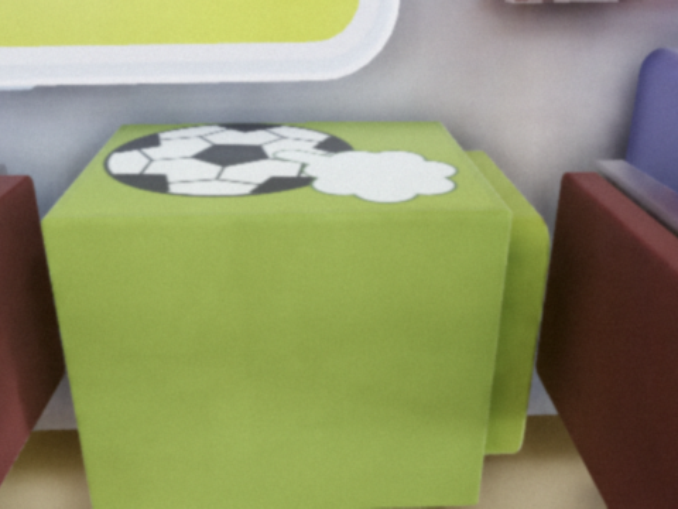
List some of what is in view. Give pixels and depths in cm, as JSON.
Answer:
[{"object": "green toy brick", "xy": [277, 255], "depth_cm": 5.9}]

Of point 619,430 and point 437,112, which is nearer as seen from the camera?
point 619,430

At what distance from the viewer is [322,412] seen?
0.066 meters

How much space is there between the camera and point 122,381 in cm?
6.3

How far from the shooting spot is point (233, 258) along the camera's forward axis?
2.30 inches

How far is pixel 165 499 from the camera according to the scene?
69 mm

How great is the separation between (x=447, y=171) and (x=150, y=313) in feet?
0.099

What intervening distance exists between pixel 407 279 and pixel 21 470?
6.5cm

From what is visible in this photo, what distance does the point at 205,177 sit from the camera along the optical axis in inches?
2.59

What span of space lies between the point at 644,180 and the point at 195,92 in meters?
0.049

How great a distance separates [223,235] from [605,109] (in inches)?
2.07

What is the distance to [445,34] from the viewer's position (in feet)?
0.269

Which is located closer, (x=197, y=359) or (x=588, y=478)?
(x=197, y=359)

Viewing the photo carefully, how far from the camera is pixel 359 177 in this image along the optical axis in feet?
0.217

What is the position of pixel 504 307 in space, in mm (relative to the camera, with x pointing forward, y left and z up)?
(65, -15, -5)

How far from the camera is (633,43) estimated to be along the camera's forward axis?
8.3cm

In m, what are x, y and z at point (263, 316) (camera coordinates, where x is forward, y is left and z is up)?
(0.061, 0.007, -0.005)
